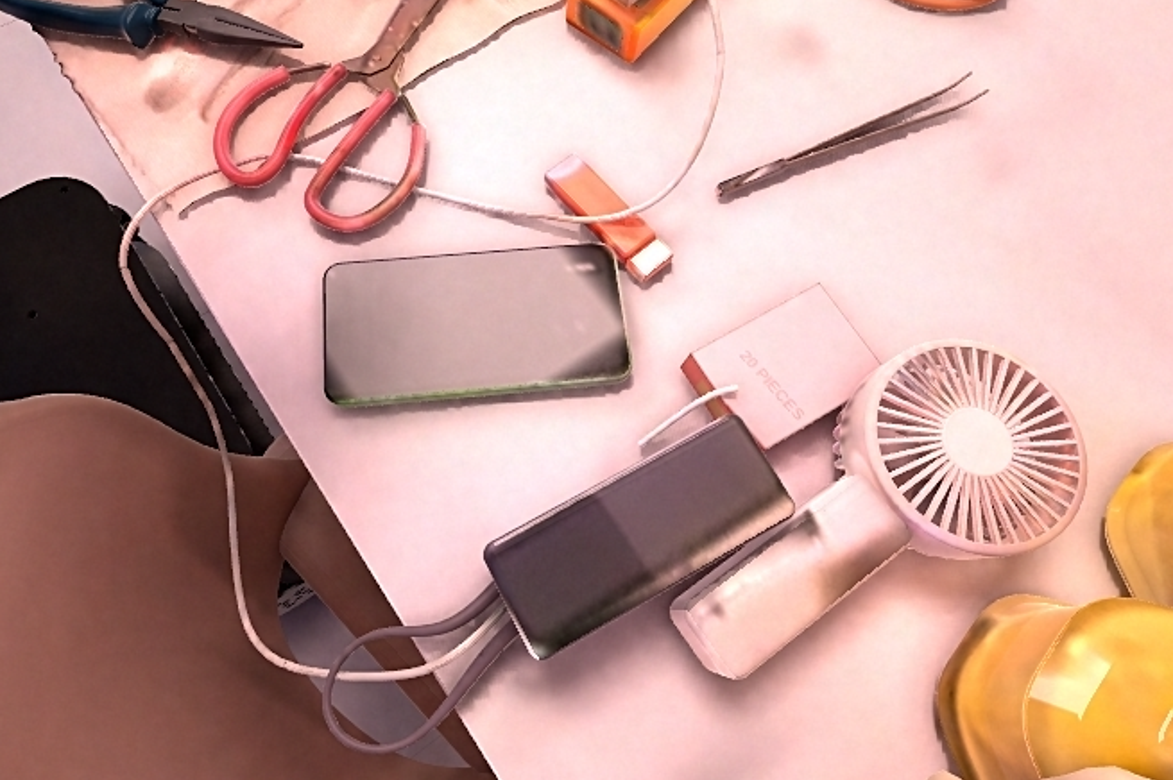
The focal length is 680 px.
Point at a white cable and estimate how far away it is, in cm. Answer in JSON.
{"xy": [693, 156], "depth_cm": 35.3}
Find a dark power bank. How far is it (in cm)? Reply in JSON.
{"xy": [661, 510], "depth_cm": 28.9}
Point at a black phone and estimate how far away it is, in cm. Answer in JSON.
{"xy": [453, 312], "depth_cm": 36.2}
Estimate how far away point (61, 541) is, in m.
0.379
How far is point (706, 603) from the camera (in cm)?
29.0
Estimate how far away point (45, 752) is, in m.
0.337
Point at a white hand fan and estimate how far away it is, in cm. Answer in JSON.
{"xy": [941, 446], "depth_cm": 30.7}
